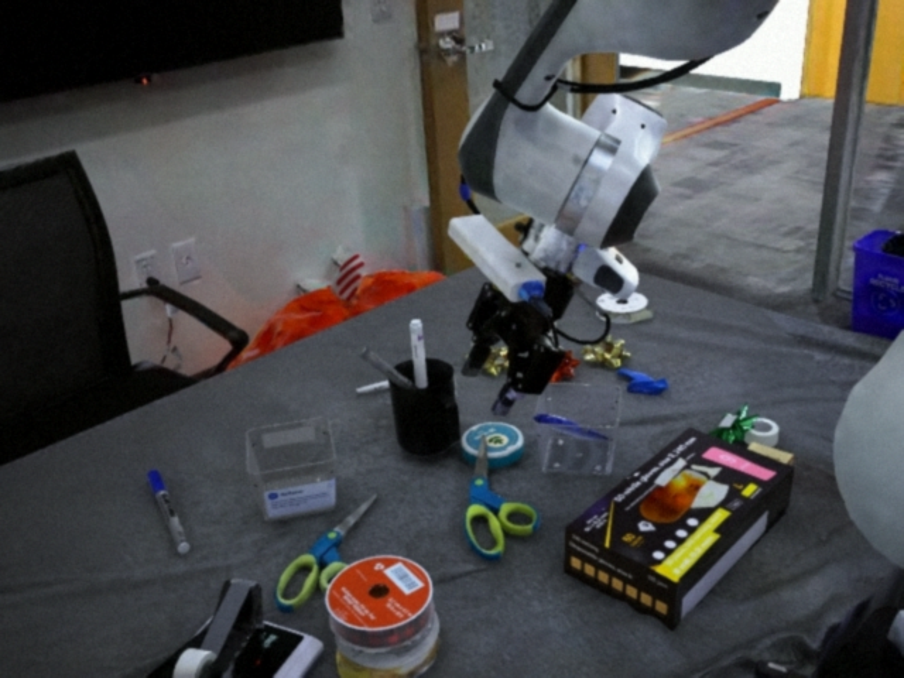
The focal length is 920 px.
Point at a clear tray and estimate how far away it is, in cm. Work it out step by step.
Location: (280, 465)
Endpoints: (284, 423), (300, 515)
Span in pixels = sqrt((300 - 284)^2 + (515 - 423)^2) = 93 px
Real span: about 11.7 cm
Distance = focal length * real span / span in pixels = 920 * 11.7 / 93 = 115.7 cm
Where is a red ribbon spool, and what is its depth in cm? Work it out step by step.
Location: (375, 622)
Endpoints: (329, 613), (431, 594)
Span in pixels = sqrt((431 - 329)^2 + (613 - 594)^2) = 104 px
Real span: about 9.5 cm
Distance = focal length * real span / span in pixels = 920 * 9.5 / 104 = 84.0 cm
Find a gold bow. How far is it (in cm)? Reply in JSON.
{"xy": [613, 352], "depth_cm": 134.7}
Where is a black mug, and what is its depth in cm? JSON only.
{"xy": [417, 410], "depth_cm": 113.3}
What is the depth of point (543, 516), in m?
1.05
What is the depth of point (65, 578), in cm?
101.0
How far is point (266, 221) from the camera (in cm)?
279.5
